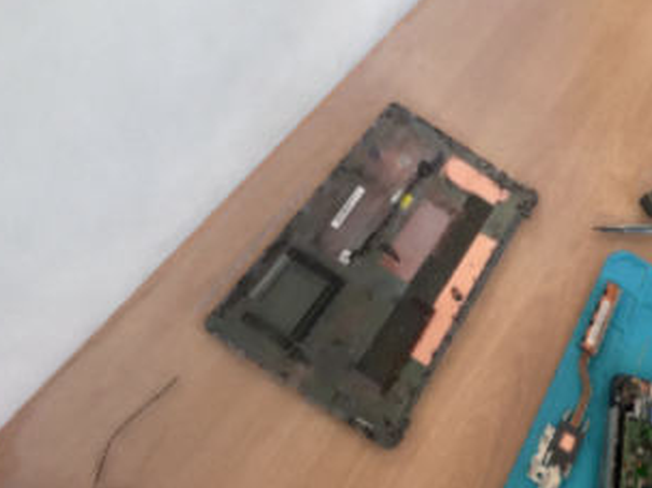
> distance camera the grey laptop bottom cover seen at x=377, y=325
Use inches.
~17.4 in
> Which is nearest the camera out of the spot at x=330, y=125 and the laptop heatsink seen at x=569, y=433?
the laptop heatsink seen at x=569, y=433
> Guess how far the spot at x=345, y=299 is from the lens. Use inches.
~17.9 in
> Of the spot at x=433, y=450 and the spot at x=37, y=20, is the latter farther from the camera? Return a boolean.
false
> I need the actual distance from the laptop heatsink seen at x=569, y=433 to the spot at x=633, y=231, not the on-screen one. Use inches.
~10.8 in
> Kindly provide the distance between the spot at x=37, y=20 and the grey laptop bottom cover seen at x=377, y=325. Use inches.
~13.7 in
